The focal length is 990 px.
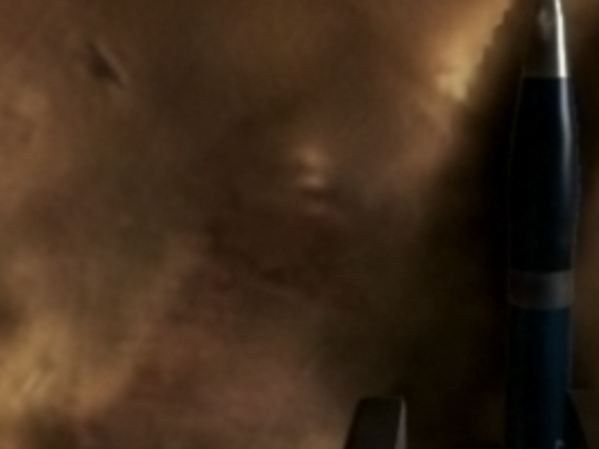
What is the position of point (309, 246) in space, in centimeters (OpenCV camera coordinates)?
(0.2, 0.4, 15.7)

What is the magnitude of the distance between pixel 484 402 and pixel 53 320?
0.075 metres

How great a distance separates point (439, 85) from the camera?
0.500 ft

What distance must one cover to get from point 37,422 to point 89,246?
2.8 cm

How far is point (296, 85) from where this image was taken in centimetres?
14.2

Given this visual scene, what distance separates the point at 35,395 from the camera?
0.487 ft

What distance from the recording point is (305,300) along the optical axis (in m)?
0.163

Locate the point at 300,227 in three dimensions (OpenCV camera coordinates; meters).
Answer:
(0.000, 0.001, 0.154)

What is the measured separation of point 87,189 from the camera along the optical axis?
0.140m

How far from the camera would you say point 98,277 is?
147 mm

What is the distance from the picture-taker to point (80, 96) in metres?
0.135

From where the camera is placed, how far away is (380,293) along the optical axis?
163 millimetres
